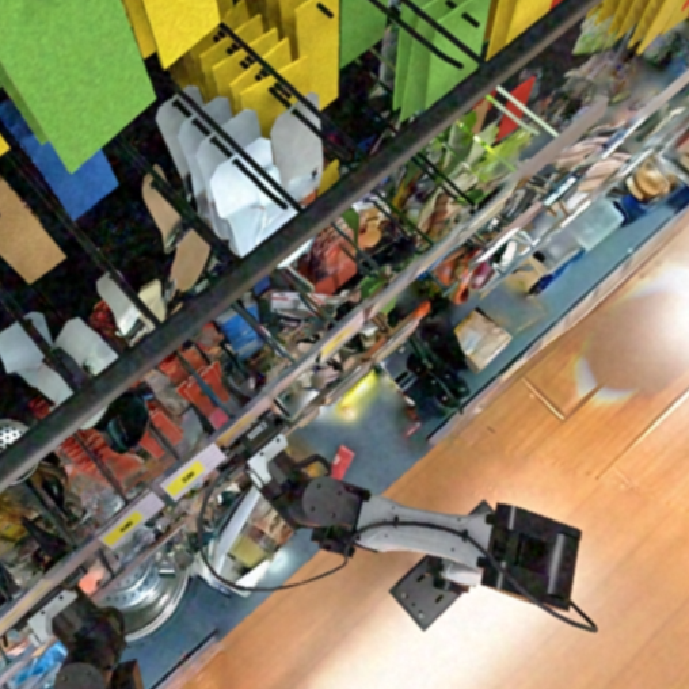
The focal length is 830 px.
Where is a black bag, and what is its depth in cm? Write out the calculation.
Location: (433, 350)
Opposite edges: (407, 395), (459, 343)
Apparent size = √((459 − 407)² + (395 − 343)²) = 74 px
Actual size ≈ 16.4 cm
Depth = focal length × actual size ÷ apparent size = 830 × 16.4 ÷ 74 = 183.9 cm
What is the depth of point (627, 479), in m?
1.944
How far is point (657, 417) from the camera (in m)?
1.992
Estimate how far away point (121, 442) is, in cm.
86.1
